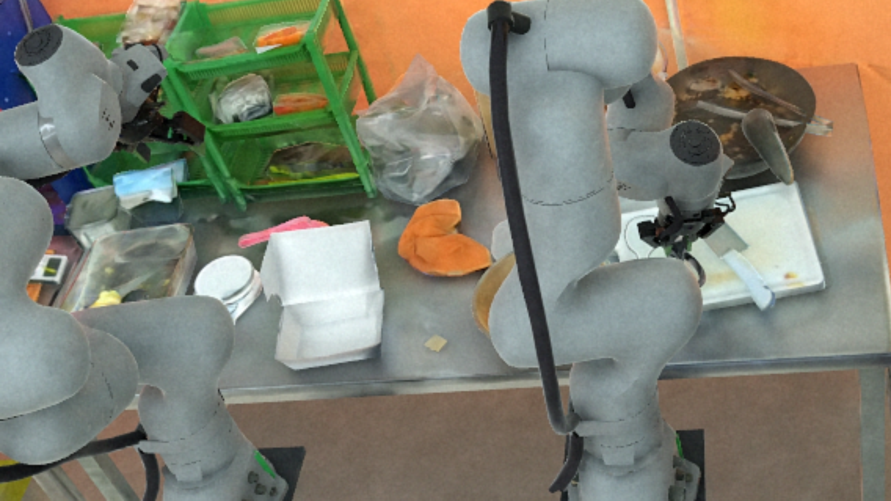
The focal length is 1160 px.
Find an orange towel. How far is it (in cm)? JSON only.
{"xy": [435, 223], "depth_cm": 206.2}
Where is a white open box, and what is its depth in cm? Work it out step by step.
Position in the image: (347, 286)
Edges: (312, 227), (334, 364)
Apparent size = √((334 - 312)² + (364 - 227)²) = 139 px
Physical size ≈ 23.2 cm
Distance = focal length × physical size / apparent size = 1160 × 23.2 / 139 = 193.6 cm
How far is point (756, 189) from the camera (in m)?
2.008
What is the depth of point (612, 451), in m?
1.499
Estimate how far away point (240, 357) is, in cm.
199.1
